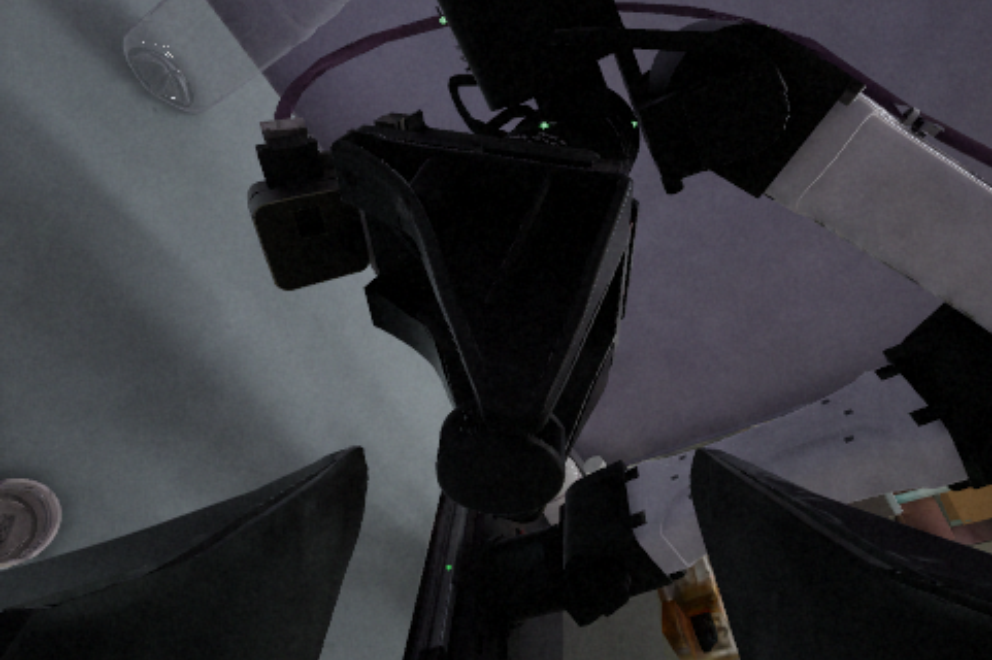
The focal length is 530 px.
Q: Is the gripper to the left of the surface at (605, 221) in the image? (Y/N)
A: Y
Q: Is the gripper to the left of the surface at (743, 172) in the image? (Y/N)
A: Y
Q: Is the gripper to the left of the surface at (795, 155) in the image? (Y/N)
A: Y
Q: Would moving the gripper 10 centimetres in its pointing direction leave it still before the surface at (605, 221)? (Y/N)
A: N
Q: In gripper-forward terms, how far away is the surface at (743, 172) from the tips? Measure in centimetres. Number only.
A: 15
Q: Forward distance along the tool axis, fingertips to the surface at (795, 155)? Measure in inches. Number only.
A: 6
